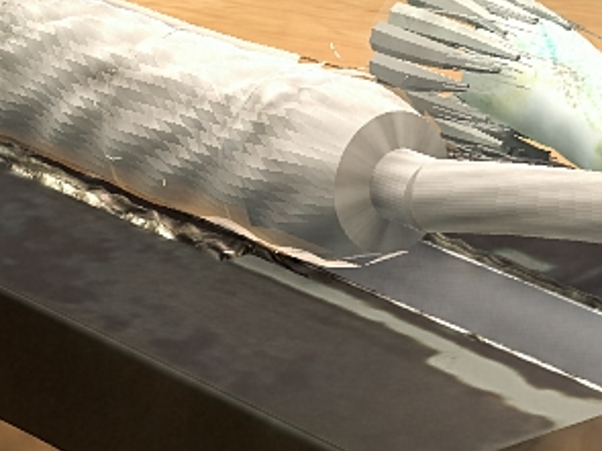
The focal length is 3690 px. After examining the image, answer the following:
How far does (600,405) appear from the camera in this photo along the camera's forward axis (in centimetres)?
32.7

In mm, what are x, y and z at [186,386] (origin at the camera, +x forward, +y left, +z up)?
(334, 10, -15)

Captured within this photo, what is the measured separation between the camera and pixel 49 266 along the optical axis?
363 mm

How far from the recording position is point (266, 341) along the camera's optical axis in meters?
0.34

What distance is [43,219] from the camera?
1.233ft

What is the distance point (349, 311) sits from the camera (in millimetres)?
350

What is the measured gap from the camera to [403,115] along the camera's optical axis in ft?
1.17

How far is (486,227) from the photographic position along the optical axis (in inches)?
13.70

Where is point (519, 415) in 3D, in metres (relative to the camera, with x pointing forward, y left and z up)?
(0.325, -0.019, -0.017)

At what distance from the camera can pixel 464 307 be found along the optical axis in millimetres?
364
